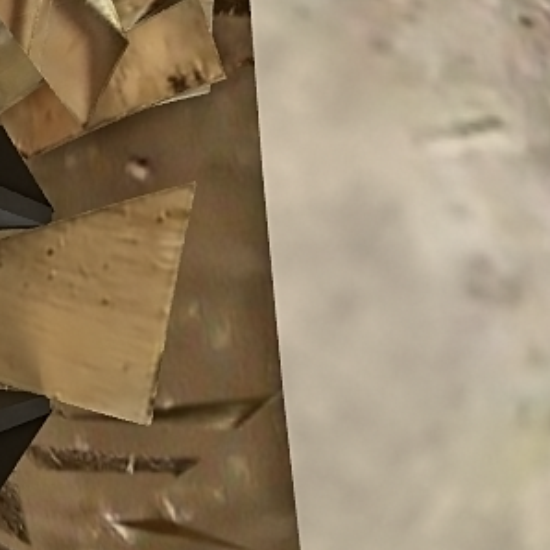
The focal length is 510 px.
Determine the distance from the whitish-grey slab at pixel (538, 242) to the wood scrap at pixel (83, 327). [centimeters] About 15.6 cm apart.
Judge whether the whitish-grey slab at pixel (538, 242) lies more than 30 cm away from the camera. No
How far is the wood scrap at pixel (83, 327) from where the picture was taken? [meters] Its depth is about 0.145 m.
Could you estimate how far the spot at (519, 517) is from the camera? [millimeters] Approximately 159 mm.
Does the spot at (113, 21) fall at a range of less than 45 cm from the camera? Yes
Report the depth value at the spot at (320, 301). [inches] Around 6.7 in.
